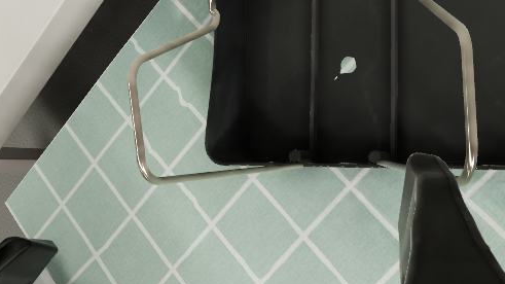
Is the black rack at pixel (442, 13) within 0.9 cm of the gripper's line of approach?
no
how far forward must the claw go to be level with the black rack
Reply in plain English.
6.0 cm from the fingertips.
